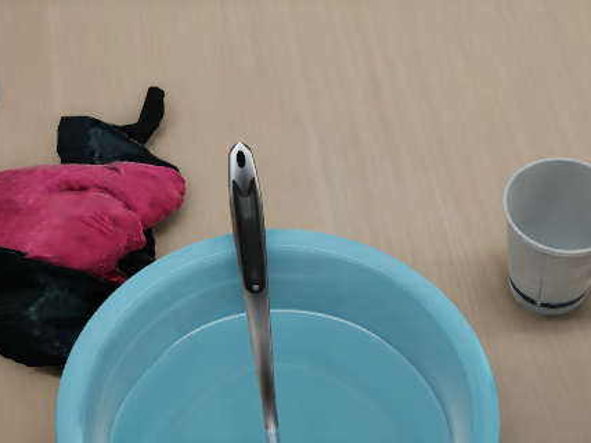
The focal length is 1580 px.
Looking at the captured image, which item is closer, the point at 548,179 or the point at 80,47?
the point at 548,179

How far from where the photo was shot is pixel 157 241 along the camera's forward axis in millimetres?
1121

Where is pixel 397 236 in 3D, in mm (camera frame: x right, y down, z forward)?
(73, 10, 1124)

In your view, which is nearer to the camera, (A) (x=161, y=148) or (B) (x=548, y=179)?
(B) (x=548, y=179)

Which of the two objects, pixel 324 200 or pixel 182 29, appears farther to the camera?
pixel 182 29

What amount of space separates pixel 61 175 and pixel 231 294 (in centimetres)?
17.8

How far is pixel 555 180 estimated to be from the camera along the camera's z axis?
3.494ft

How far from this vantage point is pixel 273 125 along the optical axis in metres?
1.19

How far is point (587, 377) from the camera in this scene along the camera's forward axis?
3.447 ft

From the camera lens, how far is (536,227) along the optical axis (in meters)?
1.09

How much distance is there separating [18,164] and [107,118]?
0.08 metres

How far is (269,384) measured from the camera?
3.200 feet

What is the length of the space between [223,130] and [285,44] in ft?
0.33

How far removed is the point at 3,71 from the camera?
4.014ft

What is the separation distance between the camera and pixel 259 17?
1.26m

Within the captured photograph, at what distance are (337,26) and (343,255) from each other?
1.028ft

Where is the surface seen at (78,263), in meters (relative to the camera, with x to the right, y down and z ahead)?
(-0.145, 0.028, 1.055)
